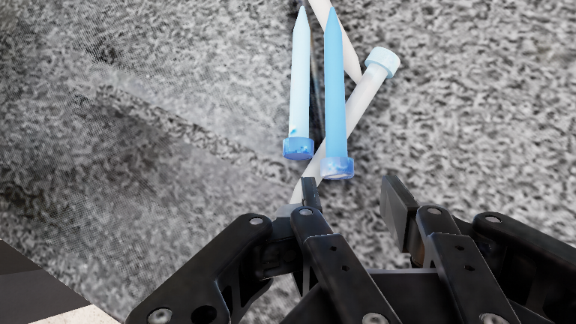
Prompt: What's the range from the camera to point (78,141)? Reply in plain English.
Response: I'd say 28.3 cm.

Prompt: Please tell me whether point (379,9) or the blue capped tube near (338,140) is farther from the camera. Reply in plain English.
Response: Point (379,9), by depth.

Prompt: How long would a straight line from point (389,98) to the blue capped tube near (338,140) be? Reply in plain English.
Response: Just about 5.5 cm.

Prompt: Pick the nearer of point (207,273) and point (69,235). Reply in plain English.
Response: Point (207,273), by the look of it.

